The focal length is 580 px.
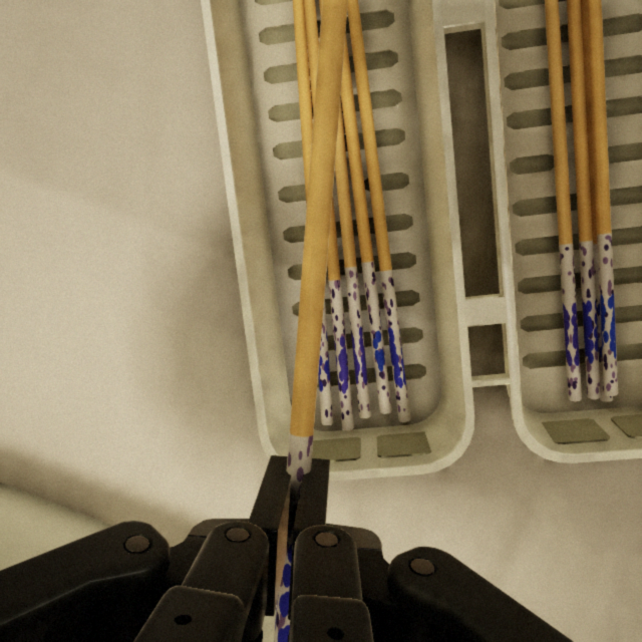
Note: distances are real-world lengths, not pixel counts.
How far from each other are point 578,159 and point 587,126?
0.015 meters

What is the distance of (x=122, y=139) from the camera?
0.297m

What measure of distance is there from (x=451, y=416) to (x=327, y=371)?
6.5cm

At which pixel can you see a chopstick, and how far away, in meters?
(402, 393), 0.293 meters

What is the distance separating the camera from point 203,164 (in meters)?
0.296

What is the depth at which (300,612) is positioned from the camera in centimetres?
8.7

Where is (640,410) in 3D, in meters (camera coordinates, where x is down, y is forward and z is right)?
(0.044, 0.287, 0.158)

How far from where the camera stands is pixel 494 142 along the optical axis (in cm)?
23.8

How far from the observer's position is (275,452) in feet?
0.871

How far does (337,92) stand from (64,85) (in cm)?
22.0

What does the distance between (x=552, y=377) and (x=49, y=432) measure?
10.72 inches

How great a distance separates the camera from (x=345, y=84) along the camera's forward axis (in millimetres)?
274

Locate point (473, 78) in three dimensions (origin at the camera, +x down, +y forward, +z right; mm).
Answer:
(-116, 279, 73)

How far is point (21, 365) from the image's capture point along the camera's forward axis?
0.321 m

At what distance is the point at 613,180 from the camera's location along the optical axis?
276mm

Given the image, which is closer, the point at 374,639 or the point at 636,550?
the point at 374,639

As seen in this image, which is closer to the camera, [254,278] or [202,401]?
[254,278]

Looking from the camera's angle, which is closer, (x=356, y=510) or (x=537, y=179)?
(x=537, y=179)
